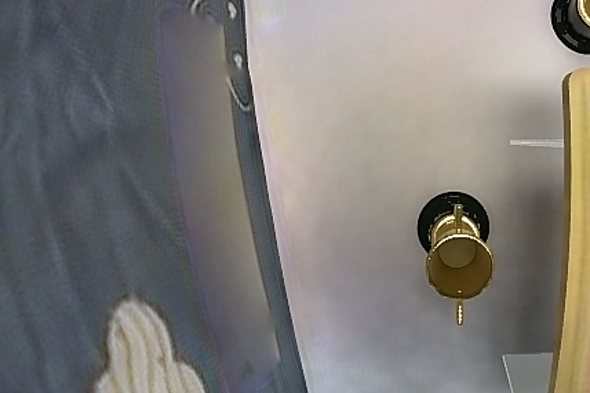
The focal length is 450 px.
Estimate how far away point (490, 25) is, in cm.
27.3
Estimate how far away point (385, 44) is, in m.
0.288
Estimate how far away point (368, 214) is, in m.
0.301
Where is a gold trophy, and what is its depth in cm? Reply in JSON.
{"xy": [466, 254], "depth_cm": 23.5}
